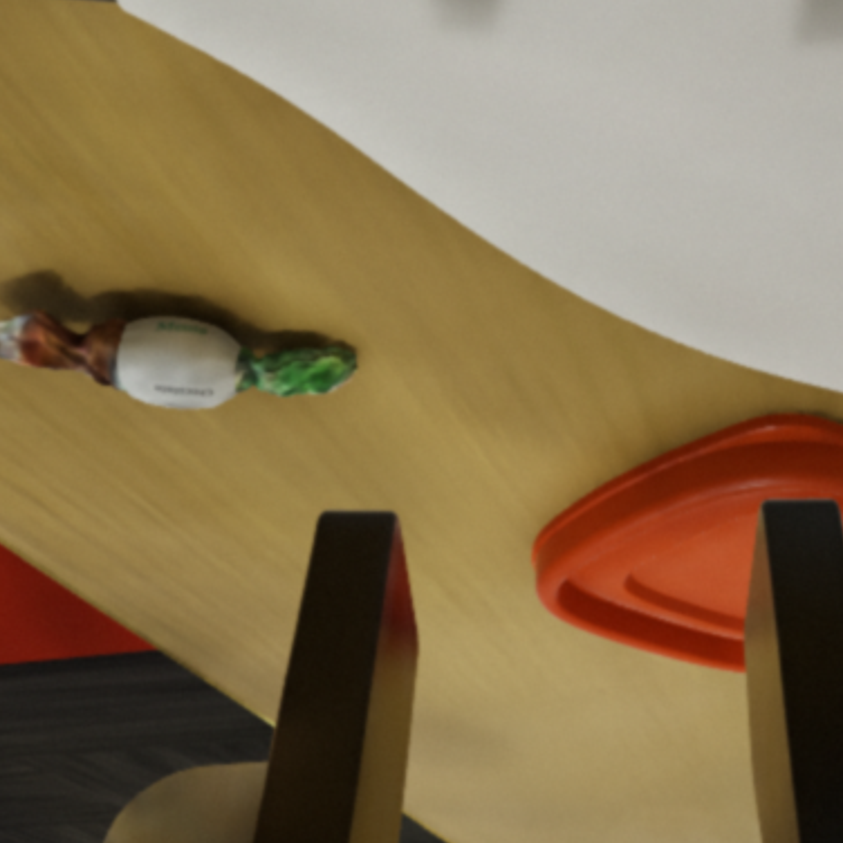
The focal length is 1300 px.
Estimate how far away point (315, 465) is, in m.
0.31
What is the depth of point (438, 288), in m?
0.24
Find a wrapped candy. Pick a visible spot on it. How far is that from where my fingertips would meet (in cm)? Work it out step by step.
Where the fingertips would meet: at (579, 570), depth ≈ 12.8 cm
Wrapped candy: at (205, 373), depth ≈ 24.7 cm
Forward = object depth − fingertip depth = 24.7 − 12.8 = 11.9 cm
Right of the fingertips ≈ -7.3 cm
Down from the fingertips ≈ -2.6 cm
Total distance = √(forward² + right² + down²) = √(11.9² + (-7.3)² + (-2.6)²) = 14.2 cm
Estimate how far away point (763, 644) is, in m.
0.12
